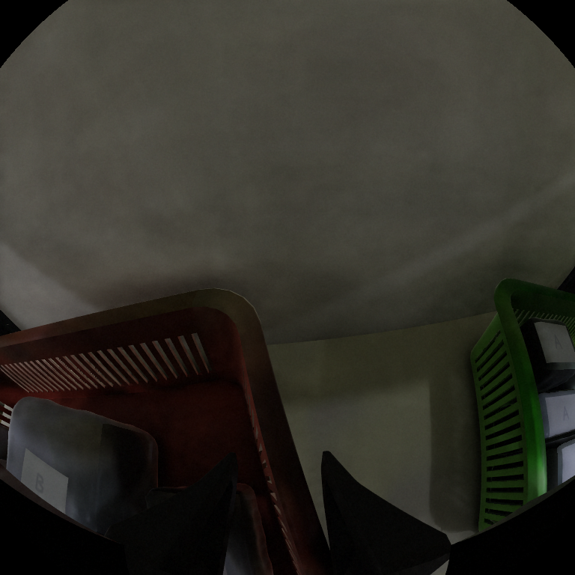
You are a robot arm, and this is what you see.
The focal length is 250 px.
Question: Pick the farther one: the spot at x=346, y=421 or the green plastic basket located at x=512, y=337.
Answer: The spot at x=346, y=421.

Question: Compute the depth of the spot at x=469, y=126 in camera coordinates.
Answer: 92 millimeters.

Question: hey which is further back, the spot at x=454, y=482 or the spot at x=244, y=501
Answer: The spot at x=454, y=482.

